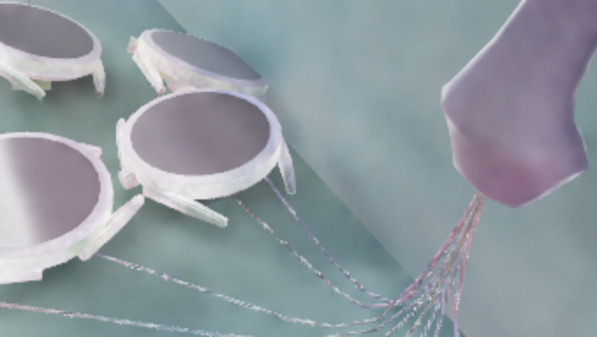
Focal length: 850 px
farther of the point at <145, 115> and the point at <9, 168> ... point at <145, 115>
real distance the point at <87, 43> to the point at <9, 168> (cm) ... 9
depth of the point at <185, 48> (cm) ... 28
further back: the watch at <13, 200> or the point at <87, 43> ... point at <87, 43>
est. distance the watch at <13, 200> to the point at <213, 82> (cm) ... 9
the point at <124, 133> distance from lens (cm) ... 24
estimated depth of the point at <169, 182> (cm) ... 22
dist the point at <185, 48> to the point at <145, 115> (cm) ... 4
